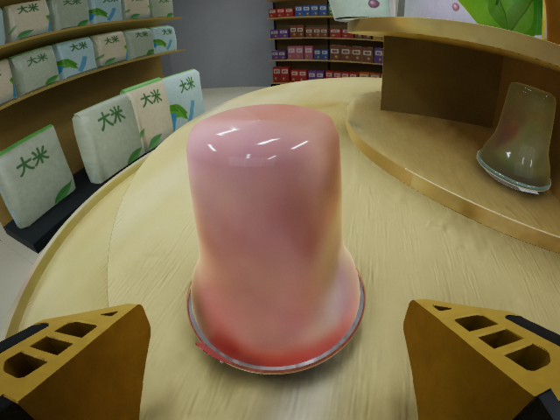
**Question:** What's the z-distance of the green jelly cup near (536, 109) from the camera?
**Answer:** 166mm or so.

**Question:** What's the z-distance of the point at (169, 241) from the camera?
**Answer:** 197mm or so.

**Question:** What's the z-distance of the point at (527, 232) from the camera?
**Answer:** 165mm or so.

**Question:** What's the z-distance of the pink jelly cup near (282, 277) from the camera?
**Answer:** 91mm or so.

**Question:** What's the z-distance of the point at (549, 252) from the camera?
**Answer:** 156mm or so.

**Question:** What's the z-distance of the point at (544, 153) from the camera?
**Answer:** 180mm or so.

**Question:** What distance is the point at (399, 124) from the camera at?
**Answer:** Estimated at 353mm.

**Question:** Are the camera and the point at (249, 122) more than 63mm apart? Write 1 for yes and 0 for no.
**Answer:** 1

